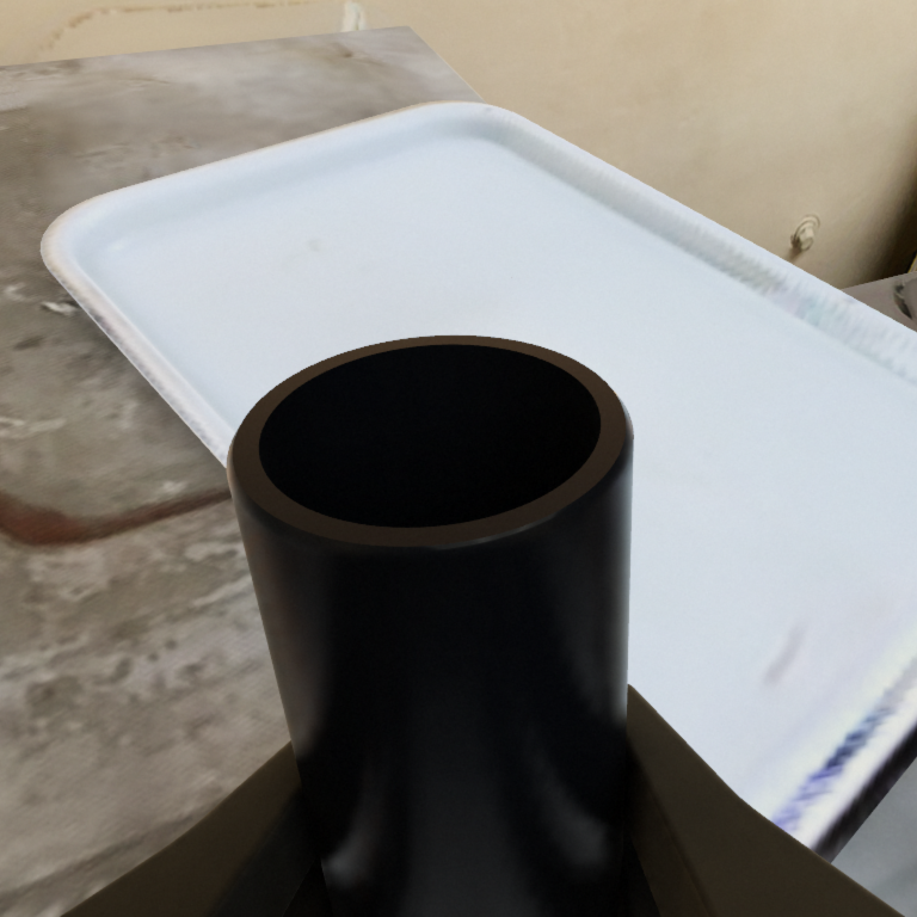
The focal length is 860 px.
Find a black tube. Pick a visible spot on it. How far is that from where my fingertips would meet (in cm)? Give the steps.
Where the fingertips would meet: at (480, 734), depth ≈ 10.8 cm
Black tube: at (475, 786), depth ≈ 6.5 cm
Ahead = object depth - fingertip depth = 6.5 - 10.8 = -4.3 cm
Right of the fingertips ≈ 0.2 cm
Down from the fingertips ≈ -1.0 cm
Distance = √(ahead² + right² + down²) = √((-4.3)² + 0.2² + (-1.0)²) = 4.4 cm
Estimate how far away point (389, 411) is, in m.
0.08
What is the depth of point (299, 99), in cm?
46.9
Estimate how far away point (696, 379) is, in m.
0.32
